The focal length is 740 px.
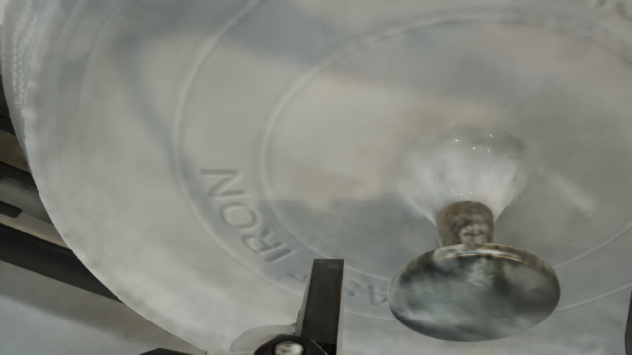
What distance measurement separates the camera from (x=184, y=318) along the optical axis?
0.239 m

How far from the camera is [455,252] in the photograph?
157 millimetres

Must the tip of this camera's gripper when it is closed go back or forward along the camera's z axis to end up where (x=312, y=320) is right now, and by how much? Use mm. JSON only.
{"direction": "back", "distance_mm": 34}

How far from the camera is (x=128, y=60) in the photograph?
16.7 cm

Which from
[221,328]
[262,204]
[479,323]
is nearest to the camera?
[479,323]

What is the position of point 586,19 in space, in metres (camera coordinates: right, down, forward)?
(0.056, -0.033, 0.155)

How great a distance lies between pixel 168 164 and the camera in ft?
0.642

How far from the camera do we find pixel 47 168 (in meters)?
0.180

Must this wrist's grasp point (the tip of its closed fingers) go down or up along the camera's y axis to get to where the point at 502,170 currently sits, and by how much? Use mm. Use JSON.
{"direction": "up", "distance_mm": 27}

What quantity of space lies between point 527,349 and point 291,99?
0.453 ft

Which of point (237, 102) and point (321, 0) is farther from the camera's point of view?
point (237, 102)

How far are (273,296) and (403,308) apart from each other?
0.258 ft

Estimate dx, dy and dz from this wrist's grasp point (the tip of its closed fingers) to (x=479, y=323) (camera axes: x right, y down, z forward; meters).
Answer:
(0.001, 0.009, 0.008)

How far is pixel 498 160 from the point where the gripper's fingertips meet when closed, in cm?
3.4

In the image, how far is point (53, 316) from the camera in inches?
20.17

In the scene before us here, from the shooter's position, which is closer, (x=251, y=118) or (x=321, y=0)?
(x=321, y=0)

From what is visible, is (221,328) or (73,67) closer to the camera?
(73,67)

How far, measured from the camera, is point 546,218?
20.6 centimetres

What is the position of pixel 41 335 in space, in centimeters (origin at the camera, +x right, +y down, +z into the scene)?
(-18.5, 10.7, 50.0)

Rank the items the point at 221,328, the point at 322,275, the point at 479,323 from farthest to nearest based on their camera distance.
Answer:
the point at 221,328
the point at 479,323
the point at 322,275

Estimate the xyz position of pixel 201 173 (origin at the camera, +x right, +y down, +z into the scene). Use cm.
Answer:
(-3.0, -0.1, 19.8)

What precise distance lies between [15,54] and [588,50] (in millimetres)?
124

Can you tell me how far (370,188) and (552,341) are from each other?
3.94 inches

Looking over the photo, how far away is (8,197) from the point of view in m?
0.475

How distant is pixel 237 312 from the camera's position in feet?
0.812

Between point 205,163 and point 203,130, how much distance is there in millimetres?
12

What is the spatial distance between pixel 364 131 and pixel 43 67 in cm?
7.6
